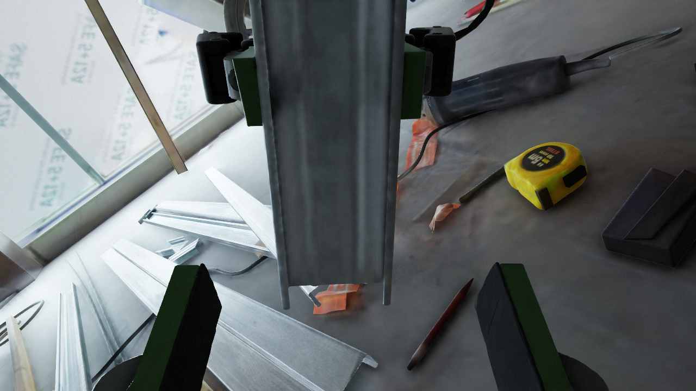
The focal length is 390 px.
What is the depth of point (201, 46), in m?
0.165
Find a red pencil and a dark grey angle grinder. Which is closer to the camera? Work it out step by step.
Red pencil: at (453, 307), depth ~ 35.3 cm
Dark grey angle grinder: at (481, 99), depth ~ 62.0 cm
Depths: 35.3 < 62.0
Closer to the camera: red pencil
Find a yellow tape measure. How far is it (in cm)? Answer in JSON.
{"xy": [537, 167], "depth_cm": 40.3}
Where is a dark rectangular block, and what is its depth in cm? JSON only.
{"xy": [654, 210], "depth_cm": 29.3}
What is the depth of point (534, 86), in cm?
56.6
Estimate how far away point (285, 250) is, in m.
0.178
